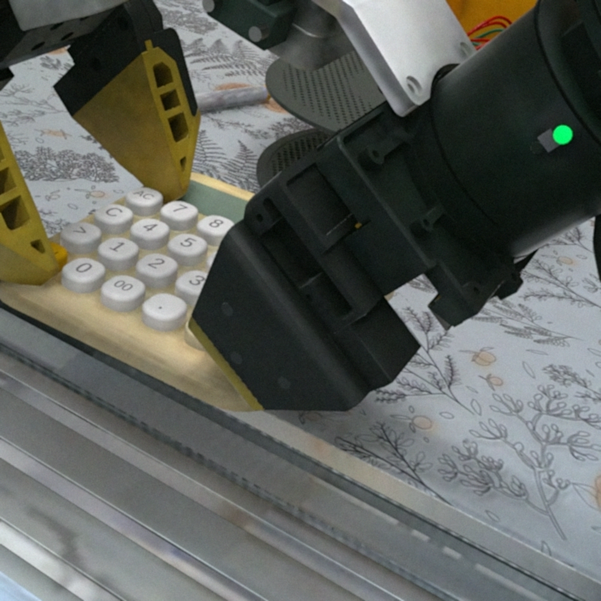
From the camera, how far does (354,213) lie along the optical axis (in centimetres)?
23.2

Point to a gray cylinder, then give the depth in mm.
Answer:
[237,99], 696 mm

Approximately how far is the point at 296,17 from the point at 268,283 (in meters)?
0.080

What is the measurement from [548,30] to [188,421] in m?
0.253

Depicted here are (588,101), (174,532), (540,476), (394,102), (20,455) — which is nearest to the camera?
(588,101)

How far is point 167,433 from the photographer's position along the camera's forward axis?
0.404m

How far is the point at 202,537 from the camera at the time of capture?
33.2 centimetres

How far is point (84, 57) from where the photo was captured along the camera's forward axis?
14.98 inches

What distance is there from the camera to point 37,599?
0.300m

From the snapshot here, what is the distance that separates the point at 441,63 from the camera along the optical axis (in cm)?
25.7

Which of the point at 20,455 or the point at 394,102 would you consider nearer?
the point at 394,102

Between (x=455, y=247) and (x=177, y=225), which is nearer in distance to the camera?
(x=455, y=247)

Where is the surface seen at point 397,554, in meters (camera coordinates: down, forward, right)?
(0.103, 0.360, 0.039)

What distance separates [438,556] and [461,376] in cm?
10.2

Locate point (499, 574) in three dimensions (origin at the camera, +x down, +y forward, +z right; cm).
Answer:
(11.4, 36.9, 8.3)

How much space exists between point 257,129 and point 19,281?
0.368 m

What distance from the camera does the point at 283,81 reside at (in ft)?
1.848

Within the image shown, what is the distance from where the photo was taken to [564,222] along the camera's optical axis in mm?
241
